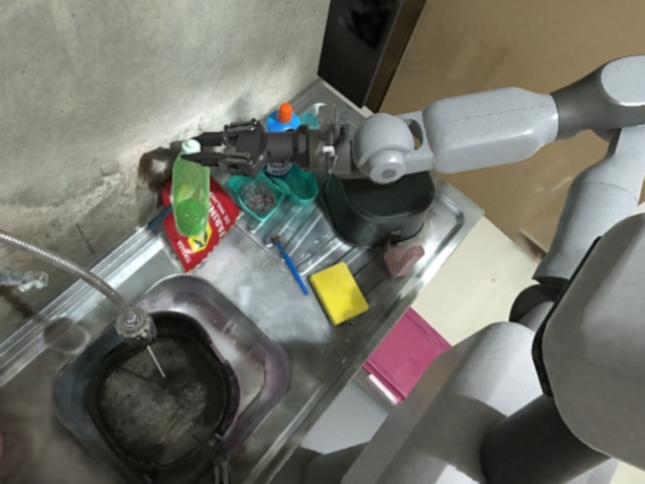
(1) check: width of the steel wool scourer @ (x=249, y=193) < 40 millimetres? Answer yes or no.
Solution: no
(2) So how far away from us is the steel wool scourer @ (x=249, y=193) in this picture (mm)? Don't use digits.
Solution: one thousand one hundred fifty-seven millimetres
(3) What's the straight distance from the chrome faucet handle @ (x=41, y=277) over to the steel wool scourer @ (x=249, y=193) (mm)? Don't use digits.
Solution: five hundred fifteen millimetres
